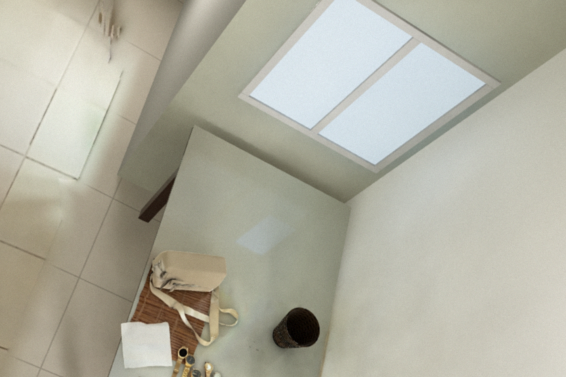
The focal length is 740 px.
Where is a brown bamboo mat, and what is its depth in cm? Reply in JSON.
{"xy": [154, 309], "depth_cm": 315.7}
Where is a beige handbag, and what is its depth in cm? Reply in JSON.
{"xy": [177, 277], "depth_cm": 310.9}
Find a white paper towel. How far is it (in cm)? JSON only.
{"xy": [140, 335], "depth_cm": 308.5}
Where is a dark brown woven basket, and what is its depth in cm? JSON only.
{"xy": [293, 334], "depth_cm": 343.4}
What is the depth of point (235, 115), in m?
3.580
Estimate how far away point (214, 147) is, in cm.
361.0
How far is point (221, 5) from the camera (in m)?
3.469
